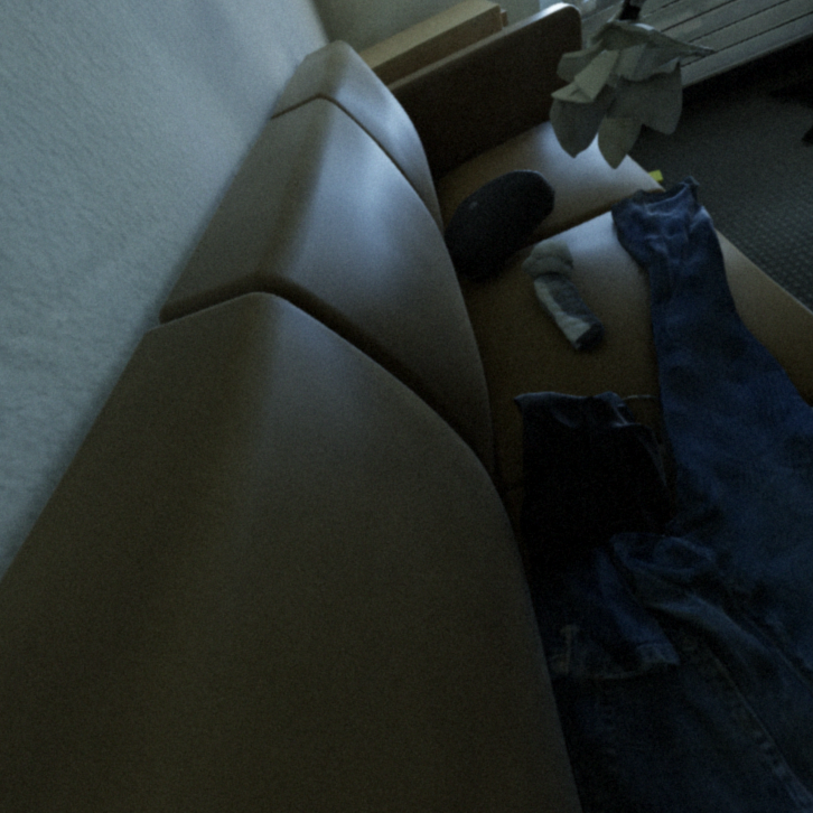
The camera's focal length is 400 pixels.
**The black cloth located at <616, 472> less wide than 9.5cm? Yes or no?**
No.

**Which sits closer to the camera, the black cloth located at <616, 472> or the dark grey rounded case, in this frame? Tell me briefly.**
the black cloth

